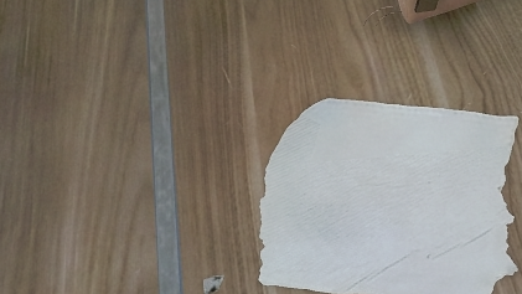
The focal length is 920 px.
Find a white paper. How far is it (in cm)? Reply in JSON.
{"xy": [393, 227], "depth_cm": 75.6}
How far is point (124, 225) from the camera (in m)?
0.79
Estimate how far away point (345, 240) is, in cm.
75.4
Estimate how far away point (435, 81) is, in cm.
85.8
